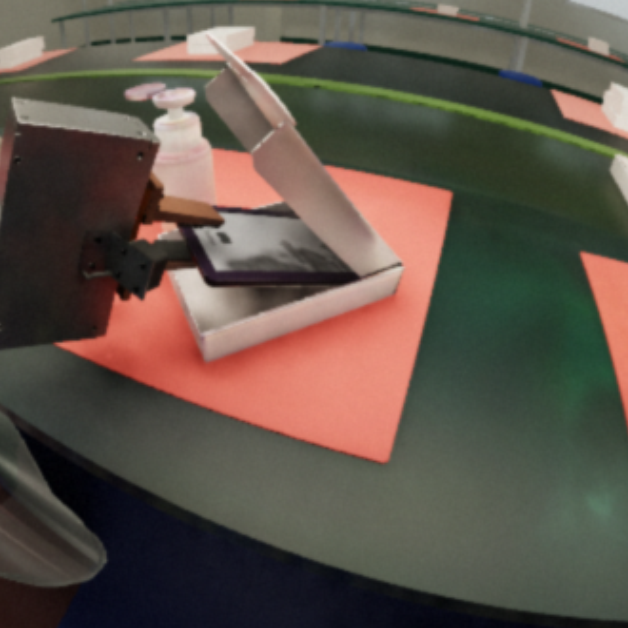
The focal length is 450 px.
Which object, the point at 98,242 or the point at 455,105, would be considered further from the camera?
the point at 455,105

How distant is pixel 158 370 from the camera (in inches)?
12.22

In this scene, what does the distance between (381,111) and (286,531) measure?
0.712m

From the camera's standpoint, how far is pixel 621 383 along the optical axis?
0.985 ft

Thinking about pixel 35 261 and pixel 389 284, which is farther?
pixel 389 284

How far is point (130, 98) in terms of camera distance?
1.155ft

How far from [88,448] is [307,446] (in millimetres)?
147

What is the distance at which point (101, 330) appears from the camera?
0.937 feet

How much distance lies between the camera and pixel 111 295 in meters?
0.273

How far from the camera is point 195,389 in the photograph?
0.300 metres

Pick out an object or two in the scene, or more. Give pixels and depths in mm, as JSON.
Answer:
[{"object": "white box", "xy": [295, 174], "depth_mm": 248}]

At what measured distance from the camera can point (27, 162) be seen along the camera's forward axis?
0.592ft

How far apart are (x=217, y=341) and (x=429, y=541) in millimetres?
187

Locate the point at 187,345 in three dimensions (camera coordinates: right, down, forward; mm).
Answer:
(-96, 24, 328)

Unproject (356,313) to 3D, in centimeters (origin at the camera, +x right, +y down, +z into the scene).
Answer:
(3.4, -0.1, 35.6)

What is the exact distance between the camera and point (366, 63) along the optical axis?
3.400 feet

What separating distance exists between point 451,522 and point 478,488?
30 millimetres

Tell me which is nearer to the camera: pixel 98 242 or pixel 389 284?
pixel 98 242
